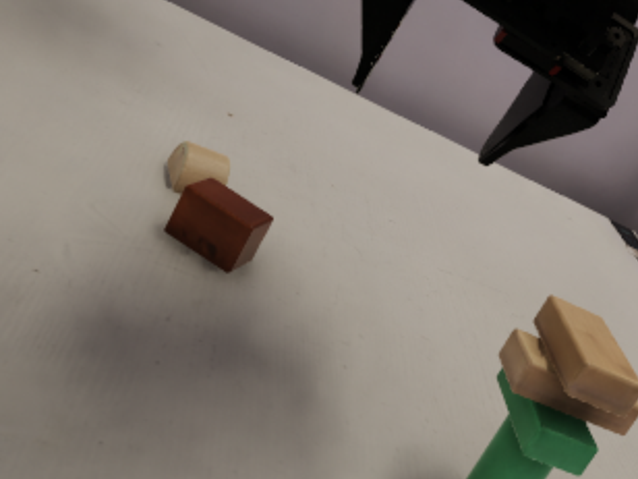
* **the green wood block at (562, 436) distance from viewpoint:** 15.3 inches
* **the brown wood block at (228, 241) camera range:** 21.6 inches
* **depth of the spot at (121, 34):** 32.7 inches
